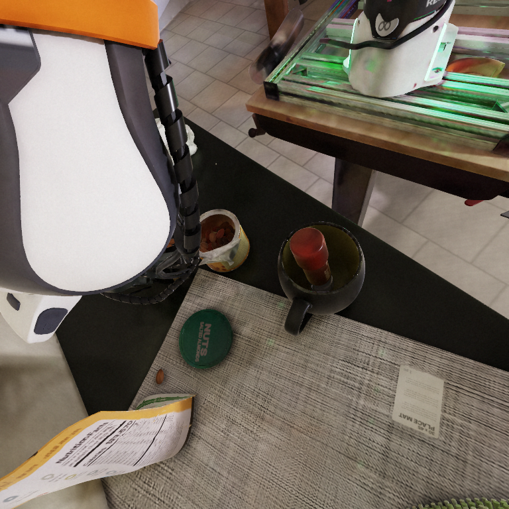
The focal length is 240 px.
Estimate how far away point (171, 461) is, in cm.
31.8
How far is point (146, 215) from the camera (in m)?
0.116
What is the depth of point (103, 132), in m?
0.089
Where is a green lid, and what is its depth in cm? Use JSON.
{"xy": [209, 332], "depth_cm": 37.0}
